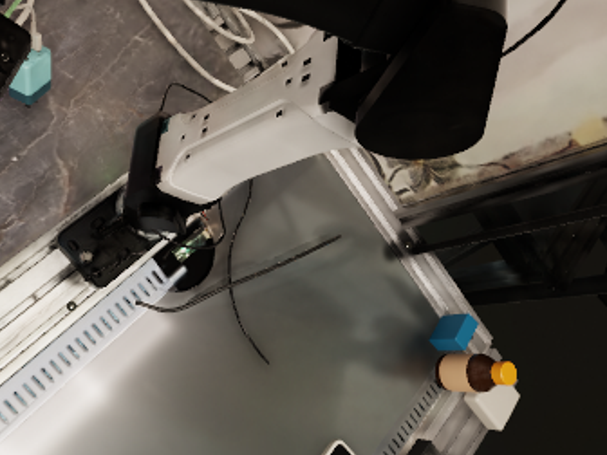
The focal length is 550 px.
**Question:** Please report the distance between the lens and the small blue box located at <447, 334>.
A: 42 cm
B: 78 cm
**Answer:** B

**Question:** How far would I have to move to get from the point at <134, 259> to the small blue box located at <447, 334> in a straight line?
A: 88 cm
B: 44 cm
**Answer:** B

**Question:** Tell me the distance between the camera and the point at <134, 259>.
A: 39 cm
B: 118 cm
C: 82 cm
D: 57 cm
**Answer:** D

